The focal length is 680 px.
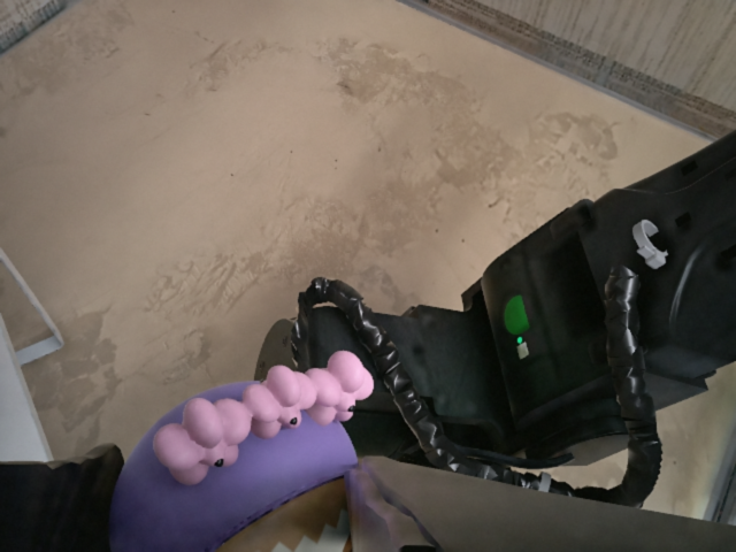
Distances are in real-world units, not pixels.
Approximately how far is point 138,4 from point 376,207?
344 mm

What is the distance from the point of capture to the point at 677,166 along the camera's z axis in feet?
0.749

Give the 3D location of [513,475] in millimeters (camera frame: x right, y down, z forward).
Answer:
(56, 76, 261)

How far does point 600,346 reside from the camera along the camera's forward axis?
0.764 ft

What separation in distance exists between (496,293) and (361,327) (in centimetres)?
6.0

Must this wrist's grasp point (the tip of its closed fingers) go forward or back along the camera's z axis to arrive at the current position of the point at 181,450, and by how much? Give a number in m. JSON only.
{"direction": "back", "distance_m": 0.024}

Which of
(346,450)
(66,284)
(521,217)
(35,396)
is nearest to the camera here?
(346,450)

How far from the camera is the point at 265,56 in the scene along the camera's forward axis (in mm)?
663

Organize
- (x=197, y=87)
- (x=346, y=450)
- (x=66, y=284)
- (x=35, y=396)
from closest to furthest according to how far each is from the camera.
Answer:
(x=346, y=450) → (x=35, y=396) → (x=66, y=284) → (x=197, y=87)

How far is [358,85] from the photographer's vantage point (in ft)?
2.132

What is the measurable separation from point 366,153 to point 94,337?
0.273 meters

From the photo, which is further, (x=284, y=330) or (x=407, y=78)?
(x=407, y=78)

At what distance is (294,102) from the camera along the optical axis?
2.077 feet

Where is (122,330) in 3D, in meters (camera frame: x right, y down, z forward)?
(-0.180, 0.040, 0.501)

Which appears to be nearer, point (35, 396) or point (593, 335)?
point (593, 335)

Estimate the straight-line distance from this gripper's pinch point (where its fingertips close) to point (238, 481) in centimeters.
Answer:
2.2

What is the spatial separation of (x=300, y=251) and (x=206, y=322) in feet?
0.309

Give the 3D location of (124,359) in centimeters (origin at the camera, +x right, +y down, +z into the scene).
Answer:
(-17.5, 6.0, 48.9)

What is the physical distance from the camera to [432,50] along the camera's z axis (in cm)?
68.3

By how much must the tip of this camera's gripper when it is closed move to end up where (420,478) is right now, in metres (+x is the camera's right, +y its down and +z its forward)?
(0.019, -0.016, -0.040)

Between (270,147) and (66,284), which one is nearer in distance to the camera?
(66,284)

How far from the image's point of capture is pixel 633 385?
0.220 metres

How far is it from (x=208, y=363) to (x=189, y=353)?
0.67 inches

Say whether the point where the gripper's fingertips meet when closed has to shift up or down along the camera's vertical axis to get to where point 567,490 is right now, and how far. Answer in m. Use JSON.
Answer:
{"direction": "down", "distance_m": 0.054}

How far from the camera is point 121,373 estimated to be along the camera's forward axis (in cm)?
48.4

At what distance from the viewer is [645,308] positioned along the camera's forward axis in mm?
223

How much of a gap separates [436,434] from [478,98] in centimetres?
46.3
